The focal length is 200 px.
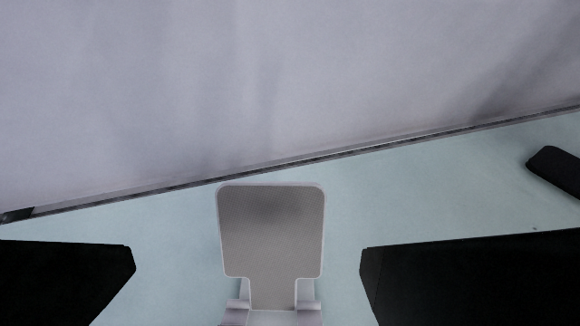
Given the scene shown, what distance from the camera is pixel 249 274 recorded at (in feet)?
0.426

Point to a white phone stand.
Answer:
(268, 215)

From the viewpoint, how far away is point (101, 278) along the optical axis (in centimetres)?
6.3

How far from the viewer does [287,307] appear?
0.450ft

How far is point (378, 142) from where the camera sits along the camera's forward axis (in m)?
0.324

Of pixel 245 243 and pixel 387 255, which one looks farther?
pixel 245 243

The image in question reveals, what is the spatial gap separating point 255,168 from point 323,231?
18.9 cm

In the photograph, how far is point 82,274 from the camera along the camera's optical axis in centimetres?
5.8

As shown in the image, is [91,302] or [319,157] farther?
[319,157]

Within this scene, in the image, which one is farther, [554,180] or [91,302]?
[554,180]

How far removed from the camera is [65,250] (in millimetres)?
54

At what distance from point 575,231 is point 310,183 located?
0.308 feet

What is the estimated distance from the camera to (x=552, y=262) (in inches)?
0.85

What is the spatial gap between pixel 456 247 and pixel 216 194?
10.7 centimetres

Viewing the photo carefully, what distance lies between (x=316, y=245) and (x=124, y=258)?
0.302 ft

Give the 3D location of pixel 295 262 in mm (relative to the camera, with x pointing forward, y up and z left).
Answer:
(127, -62, -4)

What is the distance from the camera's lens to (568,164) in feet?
0.851

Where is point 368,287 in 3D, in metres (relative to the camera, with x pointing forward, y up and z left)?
(0.067, -0.041, -0.026)
